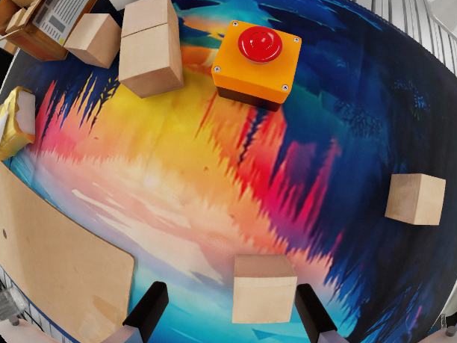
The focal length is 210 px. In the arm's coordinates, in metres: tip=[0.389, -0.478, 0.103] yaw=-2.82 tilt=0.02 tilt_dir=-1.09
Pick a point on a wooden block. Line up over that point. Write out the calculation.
Wooden block: at (263, 288)
Spot straight below the gripper: (234, 243)
Error right in the picture ~ 0.028 m
Error up in the picture ~ -0.025 m
Picture right, in the arm's axes = (cos(yaw), sin(yaw)) = (cos(-2.82), sin(-2.82)) = (-0.949, -0.316)
Picture up, in the arm's axes = (-sin(yaw), cos(yaw)) = (0.316, -0.949)
Move = error right * picture right + error up * picture up = 0.028 * (-0.949, -0.316) + (-0.025) * (0.316, -0.949) = (-0.034, 0.015) m
Goal = tip + move = (0.389, -0.478) + (-0.034, 0.015) = (0.355, -0.463) m
Distance to move = sqrt((-0.034)**2 + 0.015**2) = 0.037 m
Lined up before moving (within 0.02 m)? 0.037 >= 0.02, so no
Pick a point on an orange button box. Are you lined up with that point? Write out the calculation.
Orange button box: at (262, 53)
Spot straight below the gripper: (234, 243)
Error right in the picture ~ 0.025 m
Error up in the picture ~ 0.180 m
Picture right, in the arm's axes = (cos(yaw), sin(yaw)) = (cos(-2.82), sin(-2.82)) = (-0.949, -0.316)
Picture up, in the arm's axes = (-sin(yaw), cos(yaw)) = (0.316, -0.949)
Move = error right * picture right + error up * picture up = 0.025 * (-0.949, -0.316) + 0.180 * (0.316, -0.949) = (0.033, -0.179) m
Goal = tip + move = (0.389, -0.478) + (0.033, -0.179) = (0.422, -0.657) m
Distance to move = sqrt(0.033**2 + (-0.179)**2) = 0.182 m
Lined up (within 0.02 m)? 0.182 >= 0.02, so no
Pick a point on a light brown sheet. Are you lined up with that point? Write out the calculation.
Light brown sheet: at (63, 285)
Spot straight below the gripper: (234, 243)
Error right in the picture ~ -0.289 m
Error up in the picture ~ -0.118 m
Picture right, in the arm's axes = (cos(yaw), sin(yaw)) = (cos(-2.82), sin(-2.82)) = (-0.949, -0.316)
Picture up, in the arm's axes = (-sin(yaw), cos(yaw)) = (0.316, -0.949)
Move = error right * picture right + error up * picture up = -0.289 * (-0.949, -0.316) + (-0.118) * (0.316, -0.949) = (0.237, 0.203) m
Goal = tip + move = (0.389, -0.478) + (0.237, 0.203) = (0.626, -0.275) m
Distance to move = sqrt(0.237**2 + 0.203**2) = 0.312 m
Lined up (within 0.02 m)? 0.312 >= 0.02, so no
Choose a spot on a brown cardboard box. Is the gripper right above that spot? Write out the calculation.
Brown cardboard box: at (60, 16)
Spot straight below the gripper: (234, 243)
Error right in the picture ~ -0.286 m
Error up in the picture ~ 0.324 m
Picture right, in the arm's axes = (cos(yaw), sin(yaw)) = (cos(-2.82), sin(-2.82)) = (-0.949, -0.316)
Picture up, in the arm's axes = (-sin(yaw), cos(yaw)) = (0.316, -0.949)
Move = error right * picture right + error up * picture up = -0.286 * (-0.949, -0.316) + 0.324 * (0.316, -0.949) = (0.374, -0.217) m
Goal = tip + move = (0.389, -0.478) + (0.374, -0.217) = (0.763, -0.695) m
Distance to move = sqrt(0.374**2 + (-0.217)**2) = 0.432 m
Lined up (within 0.02 m)? 0.432 >= 0.02, so no
